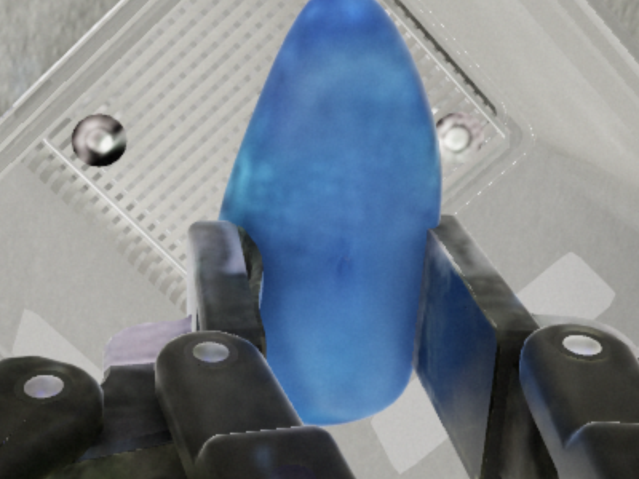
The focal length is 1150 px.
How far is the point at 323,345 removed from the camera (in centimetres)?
17.3

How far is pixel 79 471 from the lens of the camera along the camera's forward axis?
0.116 metres

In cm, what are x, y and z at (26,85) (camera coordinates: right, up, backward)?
(-6.2, 3.3, -23.6)

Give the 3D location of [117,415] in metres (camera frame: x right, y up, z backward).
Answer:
(-0.022, -0.019, -0.122)

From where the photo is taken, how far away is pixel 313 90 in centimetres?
15.5

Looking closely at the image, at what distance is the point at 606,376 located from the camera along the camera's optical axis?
0.415 feet

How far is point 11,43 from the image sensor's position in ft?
0.771

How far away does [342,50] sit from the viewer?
15.3 centimetres

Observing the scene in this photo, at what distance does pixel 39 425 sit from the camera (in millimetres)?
110

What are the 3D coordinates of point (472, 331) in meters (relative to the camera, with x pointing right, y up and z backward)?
(0.019, -0.011, -0.148)

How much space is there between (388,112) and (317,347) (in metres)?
0.038

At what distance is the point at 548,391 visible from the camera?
0.124 metres

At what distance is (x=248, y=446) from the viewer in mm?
101
